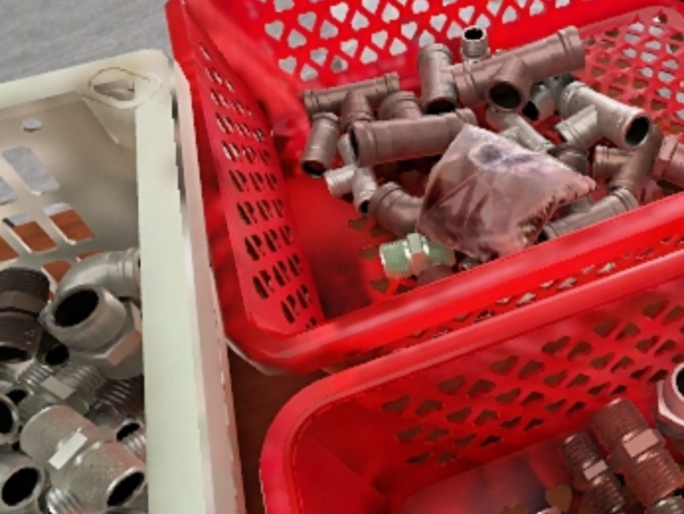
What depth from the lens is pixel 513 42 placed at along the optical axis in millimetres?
402

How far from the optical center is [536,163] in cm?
28.2

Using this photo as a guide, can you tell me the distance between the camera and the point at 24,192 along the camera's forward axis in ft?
0.957

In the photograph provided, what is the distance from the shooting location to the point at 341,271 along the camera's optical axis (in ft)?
1.092

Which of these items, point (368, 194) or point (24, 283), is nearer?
point (24, 283)

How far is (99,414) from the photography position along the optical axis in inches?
11.40

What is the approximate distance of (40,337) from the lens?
0.956ft

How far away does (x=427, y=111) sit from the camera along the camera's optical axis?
0.375 meters

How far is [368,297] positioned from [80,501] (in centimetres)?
14.6

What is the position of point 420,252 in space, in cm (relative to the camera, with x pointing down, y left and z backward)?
(-0.3, -4.1, -30.2)

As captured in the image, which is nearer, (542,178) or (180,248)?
(180,248)

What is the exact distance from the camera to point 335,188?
1.152ft

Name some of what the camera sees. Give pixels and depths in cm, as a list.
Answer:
- red basket (323, 426): 20.1 cm
- white basket (121, 176): 29.2 cm

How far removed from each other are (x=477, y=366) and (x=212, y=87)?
0.200 meters

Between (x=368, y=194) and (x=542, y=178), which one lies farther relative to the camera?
(x=368, y=194)

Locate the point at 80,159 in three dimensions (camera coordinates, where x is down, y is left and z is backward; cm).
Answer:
(-4.0, 10.3, -28.4)

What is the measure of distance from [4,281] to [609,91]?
337 millimetres

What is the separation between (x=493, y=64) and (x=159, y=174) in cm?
20.6
